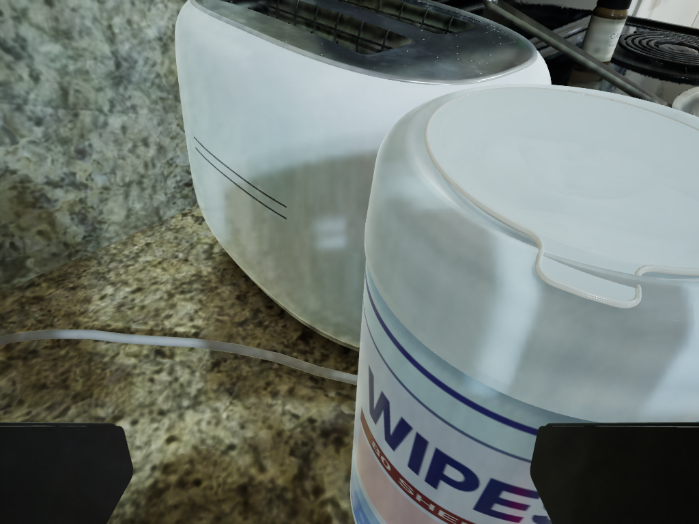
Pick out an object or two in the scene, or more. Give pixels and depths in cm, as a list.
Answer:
- small jar [611, 20]: 58.9 cm
- steel frying pan [524, 22]: 42.8 cm
- stove coil [686, 45]: 71.0 cm

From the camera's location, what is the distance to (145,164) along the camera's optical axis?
39.2 centimetres

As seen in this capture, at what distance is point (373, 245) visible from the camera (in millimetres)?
111

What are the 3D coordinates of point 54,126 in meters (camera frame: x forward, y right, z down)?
(0.326, -0.220, -0.101)

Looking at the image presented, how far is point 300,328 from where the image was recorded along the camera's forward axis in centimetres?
33.5

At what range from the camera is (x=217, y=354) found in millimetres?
315

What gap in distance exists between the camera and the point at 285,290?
299 millimetres

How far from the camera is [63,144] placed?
1.103 ft

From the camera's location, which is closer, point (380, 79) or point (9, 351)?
point (380, 79)

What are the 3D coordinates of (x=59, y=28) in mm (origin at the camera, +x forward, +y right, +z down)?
(300, -199, -160)

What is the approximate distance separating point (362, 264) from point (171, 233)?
249 millimetres

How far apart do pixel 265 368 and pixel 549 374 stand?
251 mm

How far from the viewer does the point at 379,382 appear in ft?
0.435

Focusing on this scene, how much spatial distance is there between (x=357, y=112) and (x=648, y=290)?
0.157 m

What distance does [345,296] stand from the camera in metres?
0.264

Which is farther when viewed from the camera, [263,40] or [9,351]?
[9,351]

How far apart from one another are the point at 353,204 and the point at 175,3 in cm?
25.3

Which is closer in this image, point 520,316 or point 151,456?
point 520,316
